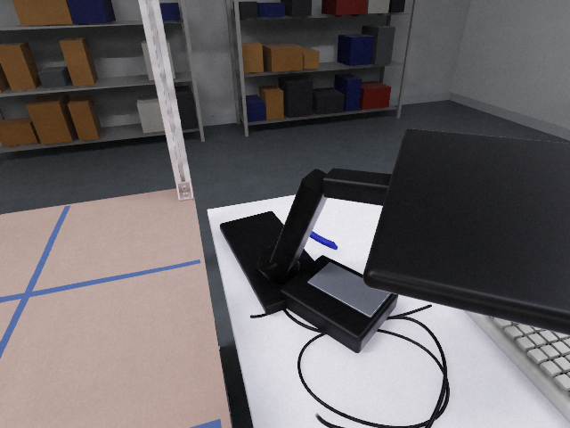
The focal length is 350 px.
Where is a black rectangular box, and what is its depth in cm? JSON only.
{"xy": [340, 283], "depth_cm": 55.3}
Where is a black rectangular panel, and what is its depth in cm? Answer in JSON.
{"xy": [434, 244], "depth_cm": 28.3}
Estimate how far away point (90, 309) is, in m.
0.44
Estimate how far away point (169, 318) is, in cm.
42.6
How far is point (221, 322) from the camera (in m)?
1.37
